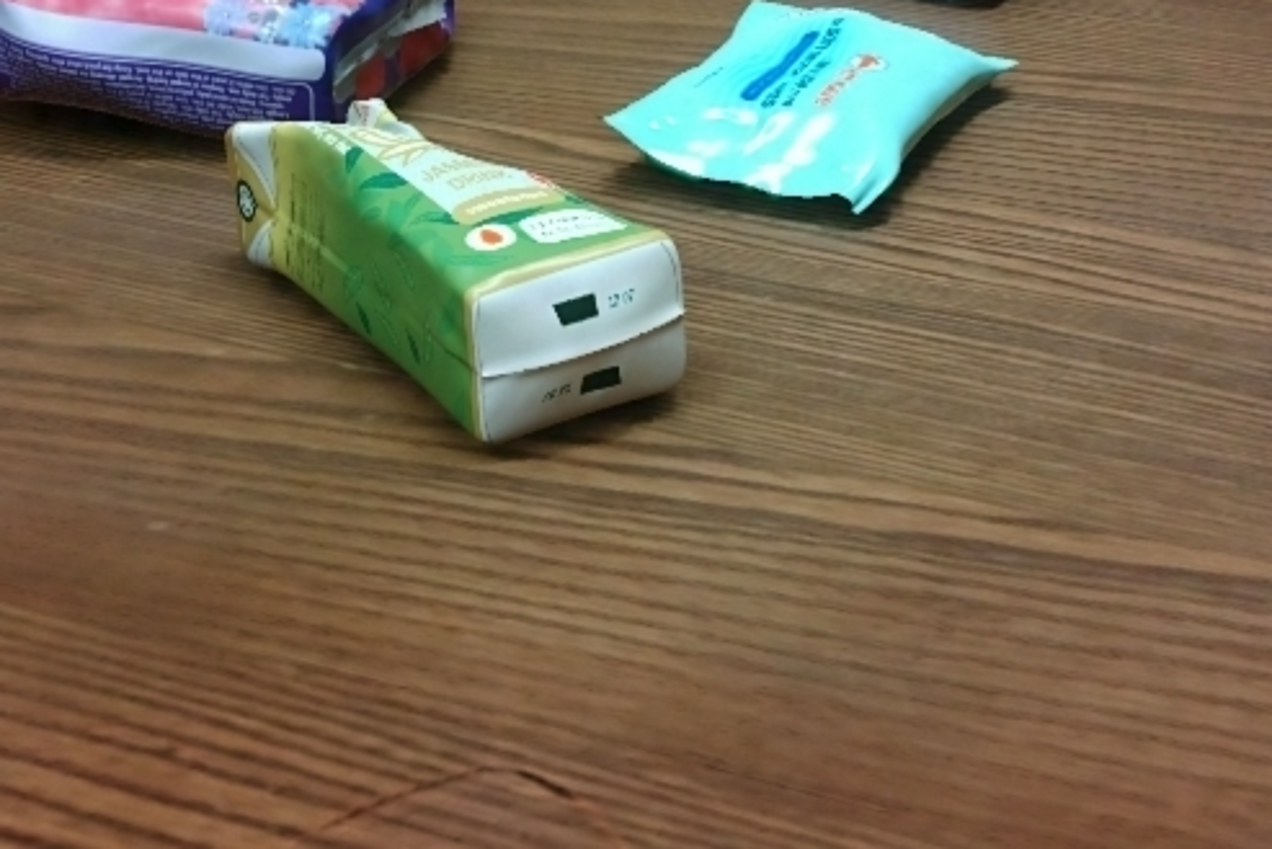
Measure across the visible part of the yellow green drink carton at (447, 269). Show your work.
Real size ≈ 5.0 cm
Edges: (402, 366), (496, 165)
Apparent size = √((496 − 402)² + (366 − 165)²) = 222 px
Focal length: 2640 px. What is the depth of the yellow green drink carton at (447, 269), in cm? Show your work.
Distance = focal length × real size / apparent size = 2640 × 5.0 / 222 = 59.5 cm
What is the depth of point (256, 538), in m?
0.532
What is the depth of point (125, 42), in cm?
72.5
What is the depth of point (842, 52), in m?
0.730
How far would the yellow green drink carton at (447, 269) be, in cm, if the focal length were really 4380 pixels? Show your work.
Distance = focal length × real size / apparent size = 4380 × 5.0 / 222 = 98.6 cm
